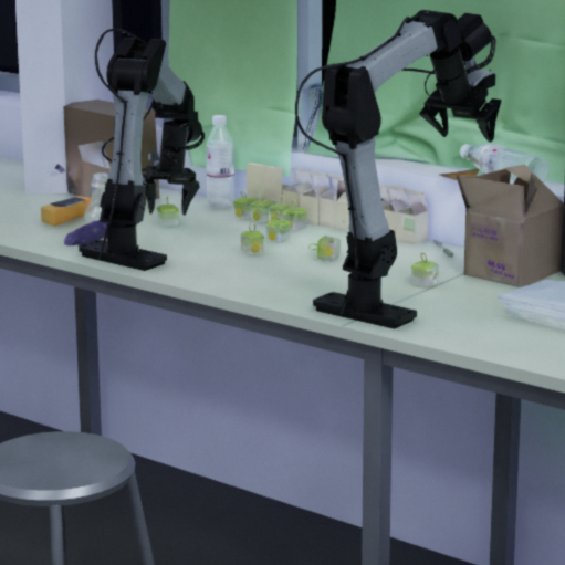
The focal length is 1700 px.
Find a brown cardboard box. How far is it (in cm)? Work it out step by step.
Location: (521, 227)
Edge pixels: (507, 167), (517, 287)
Span in pixels = sqrt((517 - 507)**2 + (287 - 167)**2) = 120 px
Physical span ~ 25.0 cm
Distance from the camera = focal length * physical span / span in pixels = 1700 * 25.0 / 120 = 354.2 cm
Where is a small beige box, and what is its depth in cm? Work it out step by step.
Location: (408, 228)
Edge pixels: (411, 190), (411, 244)
Span in pixels = 244 - 190 = 54 px
Physical span ~ 11.7 cm
Distance from the camera = focal length * physical span / span in pixels = 1700 * 11.7 / 54 = 368.3 cm
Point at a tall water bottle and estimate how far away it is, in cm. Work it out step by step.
Location: (225, 171)
Edge pixels: (219, 125), (221, 207)
Span in pixels = sqrt((221 - 219)**2 + (207 - 125)**2) = 82 px
Physical span ~ 19.3 cm
Distance from the camera = focal length * physical span / span in pixels = 1700 * 19.3 / 82 = 400.1 cm
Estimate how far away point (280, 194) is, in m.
3.872
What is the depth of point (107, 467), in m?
3.244
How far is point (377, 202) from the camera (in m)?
3.124
